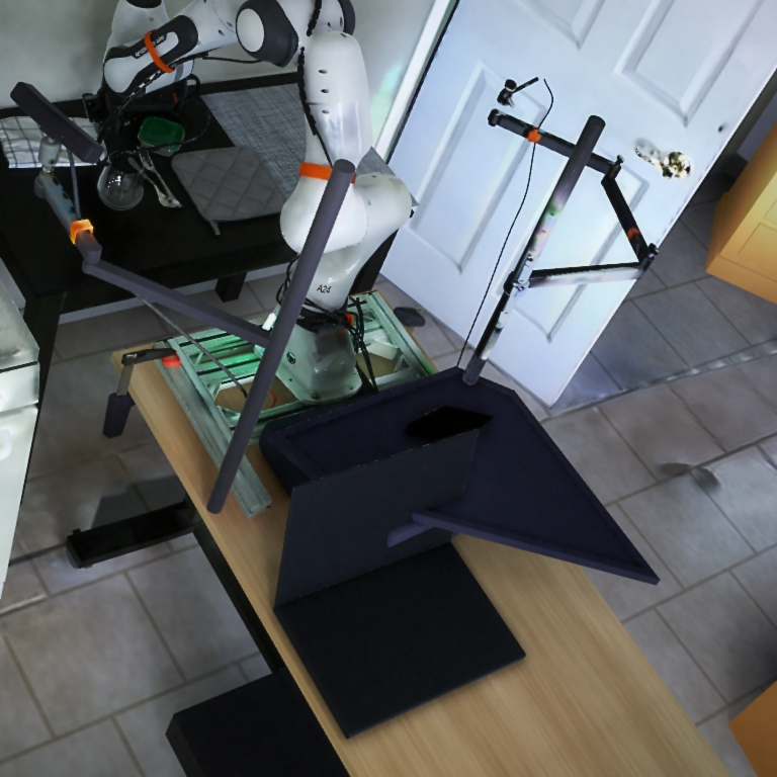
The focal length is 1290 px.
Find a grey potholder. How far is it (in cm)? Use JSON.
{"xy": [225, 175], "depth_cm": 274.6}
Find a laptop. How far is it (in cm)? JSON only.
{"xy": [359, 641], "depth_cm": 210.6}
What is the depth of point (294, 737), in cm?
256.4
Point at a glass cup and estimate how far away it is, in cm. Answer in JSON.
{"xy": [120, 172], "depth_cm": 249.7}
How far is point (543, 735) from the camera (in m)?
2.127
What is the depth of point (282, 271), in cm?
370.6
